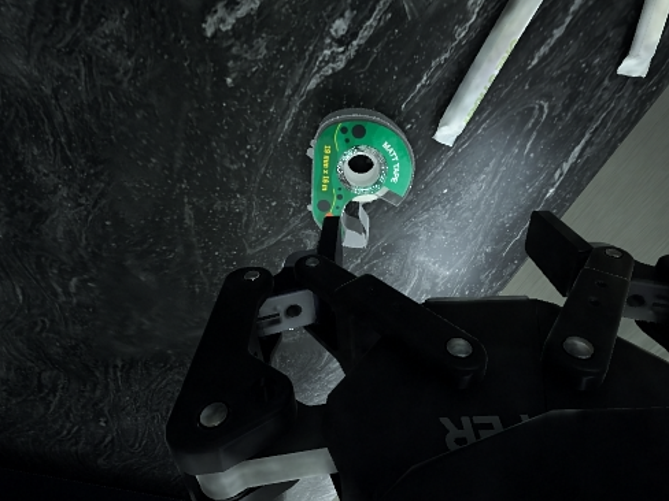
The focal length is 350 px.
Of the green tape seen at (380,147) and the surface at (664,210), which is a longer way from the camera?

the surface at (664,210)

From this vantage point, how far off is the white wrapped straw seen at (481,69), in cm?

20.3 centimeters

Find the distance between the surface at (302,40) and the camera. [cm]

21.7 centimeters

